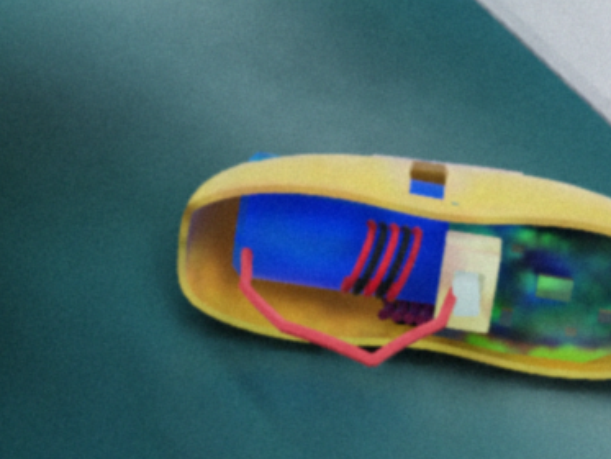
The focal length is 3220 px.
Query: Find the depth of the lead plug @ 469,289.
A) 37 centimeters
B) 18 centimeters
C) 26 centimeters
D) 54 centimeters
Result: D) 54 centimeters
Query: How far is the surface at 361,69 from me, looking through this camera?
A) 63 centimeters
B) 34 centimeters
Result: A) 63 centimeters
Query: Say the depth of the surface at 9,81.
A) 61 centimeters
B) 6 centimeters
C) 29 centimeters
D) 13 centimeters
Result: A) 61 centimeters
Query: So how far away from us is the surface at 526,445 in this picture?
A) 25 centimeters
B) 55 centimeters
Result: B) 55 centimeters
